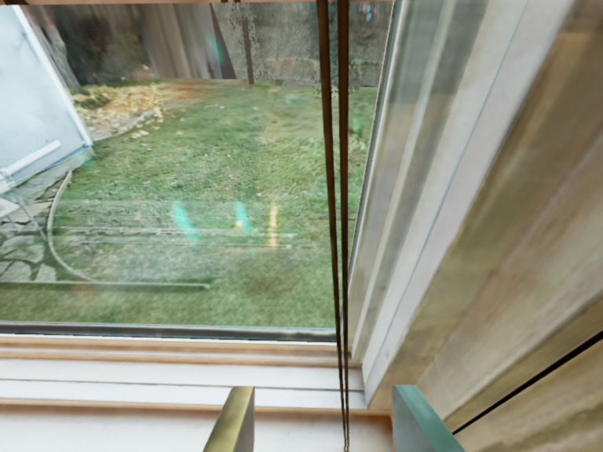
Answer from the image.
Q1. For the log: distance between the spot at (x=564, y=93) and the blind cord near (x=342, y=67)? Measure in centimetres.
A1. roughly 9.0 centimetres

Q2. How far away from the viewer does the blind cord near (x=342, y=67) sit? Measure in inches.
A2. roughly 1.4 inches

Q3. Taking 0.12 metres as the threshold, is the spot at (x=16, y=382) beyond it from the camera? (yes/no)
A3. yes

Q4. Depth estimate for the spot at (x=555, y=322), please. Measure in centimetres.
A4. roughly 10.0 centimetres

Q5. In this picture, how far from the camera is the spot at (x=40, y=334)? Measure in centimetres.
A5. roughly 32.0 centimetres

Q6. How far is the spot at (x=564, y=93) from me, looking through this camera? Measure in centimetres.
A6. roughly 7.9 centimetres

